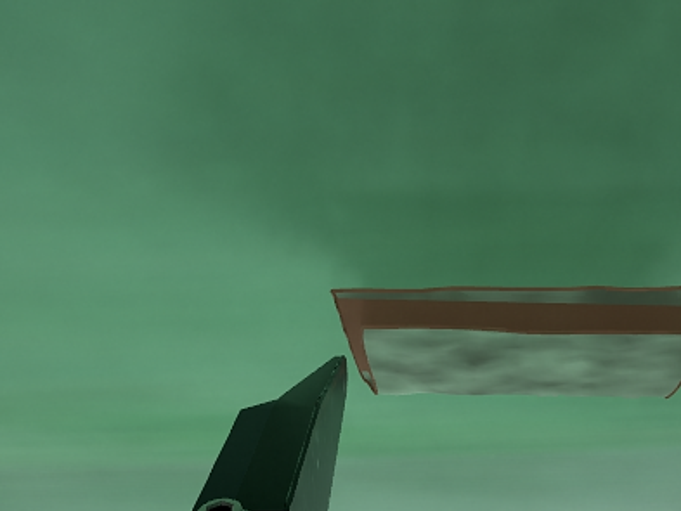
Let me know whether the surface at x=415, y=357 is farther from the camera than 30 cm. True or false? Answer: False.
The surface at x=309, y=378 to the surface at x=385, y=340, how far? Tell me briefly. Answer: About 1.5 cm, straight-line.
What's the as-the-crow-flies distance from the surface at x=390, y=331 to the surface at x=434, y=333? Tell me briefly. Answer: Roughly 0.7 cm.
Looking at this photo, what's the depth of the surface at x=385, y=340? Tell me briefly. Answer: About 14.4 cm from the camera.
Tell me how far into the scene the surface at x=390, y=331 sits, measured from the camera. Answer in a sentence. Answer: I'd estimate 13.7 cm.
